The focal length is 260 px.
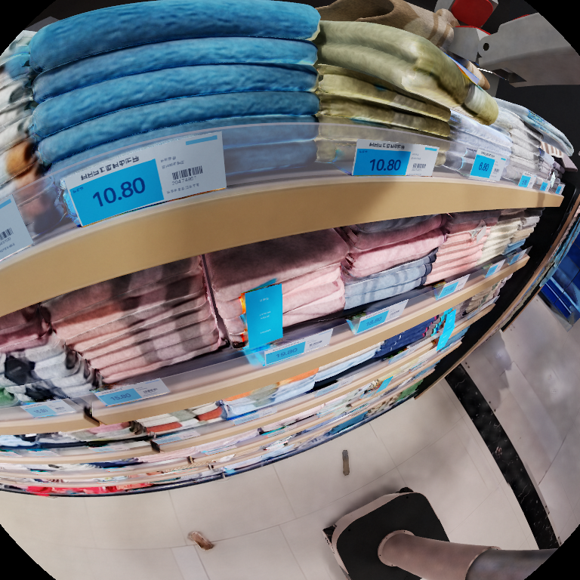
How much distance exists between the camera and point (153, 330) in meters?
0.265

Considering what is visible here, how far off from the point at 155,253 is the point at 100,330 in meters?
0.165

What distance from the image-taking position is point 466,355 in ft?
3.259

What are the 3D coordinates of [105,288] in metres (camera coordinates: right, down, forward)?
(-0.176, -0.002, 0.201)

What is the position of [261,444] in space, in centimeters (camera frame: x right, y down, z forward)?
(-8.9, 48.6, 70.5)

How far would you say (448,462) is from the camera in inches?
43.52

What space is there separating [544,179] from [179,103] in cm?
63.4

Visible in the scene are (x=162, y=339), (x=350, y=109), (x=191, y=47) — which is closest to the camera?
(x=191, y=47)

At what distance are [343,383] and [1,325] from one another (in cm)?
61.8

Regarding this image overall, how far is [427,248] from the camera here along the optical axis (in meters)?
0.360

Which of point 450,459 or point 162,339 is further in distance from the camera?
point 450,459

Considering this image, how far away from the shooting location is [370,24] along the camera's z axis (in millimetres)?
89

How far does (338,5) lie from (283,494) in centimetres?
156.8

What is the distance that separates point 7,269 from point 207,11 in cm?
19.7

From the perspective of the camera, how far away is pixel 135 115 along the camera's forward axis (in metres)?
0.100

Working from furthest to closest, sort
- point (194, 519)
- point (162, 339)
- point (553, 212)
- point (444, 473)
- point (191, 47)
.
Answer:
point (444, 473), point (194, 519), point (553, 212), point (162, 339), point (191, 47)

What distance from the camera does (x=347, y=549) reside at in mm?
666

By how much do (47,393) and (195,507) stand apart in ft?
3.975

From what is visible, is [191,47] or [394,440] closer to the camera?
[191,47]

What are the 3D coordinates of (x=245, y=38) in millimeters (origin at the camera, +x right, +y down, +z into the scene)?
(-27, -153, 101)

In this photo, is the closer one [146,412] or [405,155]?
[405,155]

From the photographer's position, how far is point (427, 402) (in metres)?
1.399

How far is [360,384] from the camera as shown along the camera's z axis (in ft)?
1.896
